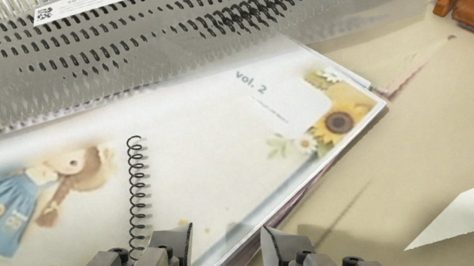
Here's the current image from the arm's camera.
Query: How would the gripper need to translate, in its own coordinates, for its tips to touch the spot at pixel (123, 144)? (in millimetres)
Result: The move is 55 mm left, 22 mm up and 87 mm forward.
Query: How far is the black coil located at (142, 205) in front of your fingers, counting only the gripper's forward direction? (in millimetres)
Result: Roughly 51 mm.
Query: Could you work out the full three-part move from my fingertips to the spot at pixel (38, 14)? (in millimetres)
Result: About 108 mm left, 93 mm up and 121 mm forward.
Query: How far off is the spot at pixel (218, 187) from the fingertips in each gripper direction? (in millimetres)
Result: 3 mm left, 3 mm up and 67 mm forward in the gripper frame.
